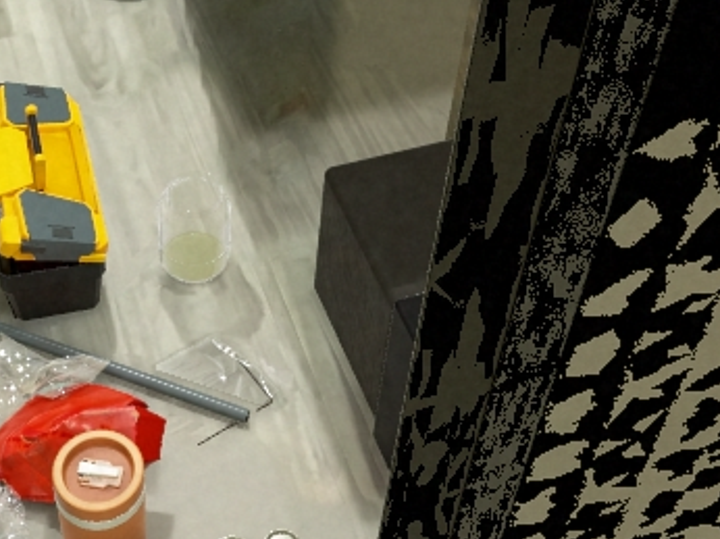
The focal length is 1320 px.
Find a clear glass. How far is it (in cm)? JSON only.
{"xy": [182, 238], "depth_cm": 214.6}
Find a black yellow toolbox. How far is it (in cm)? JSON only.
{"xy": [40, 186], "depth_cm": 210.2}
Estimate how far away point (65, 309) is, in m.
2.17
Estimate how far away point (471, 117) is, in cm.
104.9
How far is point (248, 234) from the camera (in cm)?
231.6
